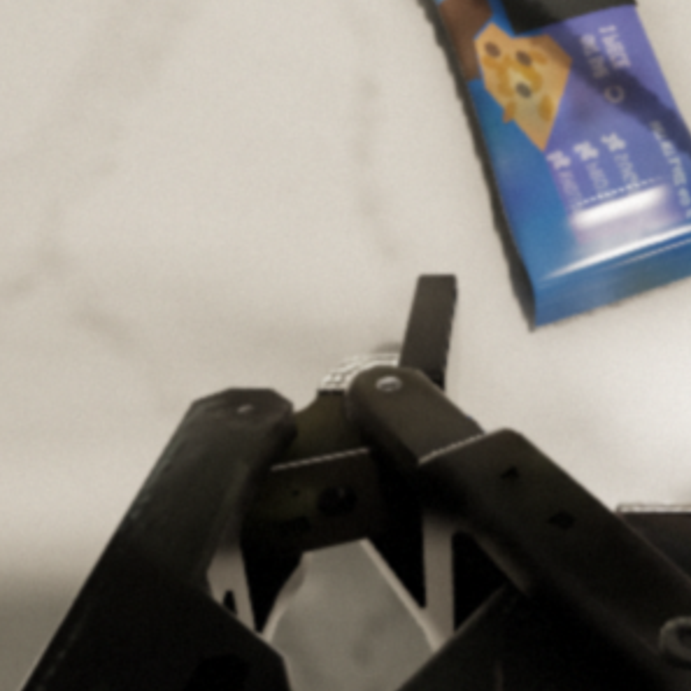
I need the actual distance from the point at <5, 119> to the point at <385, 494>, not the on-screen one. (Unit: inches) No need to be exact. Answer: About 6 in.
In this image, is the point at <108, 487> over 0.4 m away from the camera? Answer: No
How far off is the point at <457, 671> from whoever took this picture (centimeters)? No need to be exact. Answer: Estimated at 8 cm.
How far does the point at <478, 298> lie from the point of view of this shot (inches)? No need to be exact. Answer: I'd estimate 8 in.
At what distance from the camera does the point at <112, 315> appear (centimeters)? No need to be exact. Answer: Depth: 21 cm.
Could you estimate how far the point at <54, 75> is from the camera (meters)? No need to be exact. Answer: About 0.23 m.
